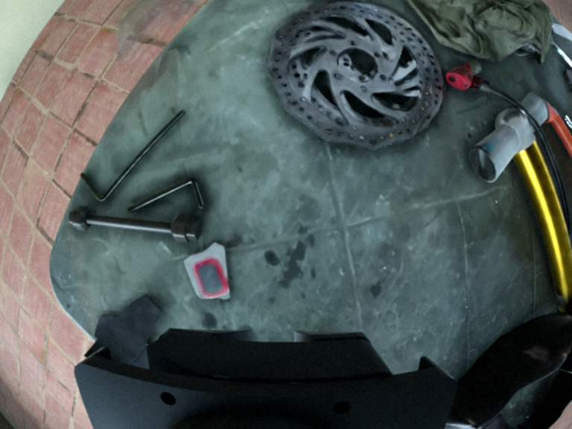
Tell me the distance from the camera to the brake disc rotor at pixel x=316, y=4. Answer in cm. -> about 20.2 centimetres
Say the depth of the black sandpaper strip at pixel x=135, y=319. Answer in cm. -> about 19.5 centimetres
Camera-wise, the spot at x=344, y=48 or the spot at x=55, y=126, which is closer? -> the spot at x=344, y=48
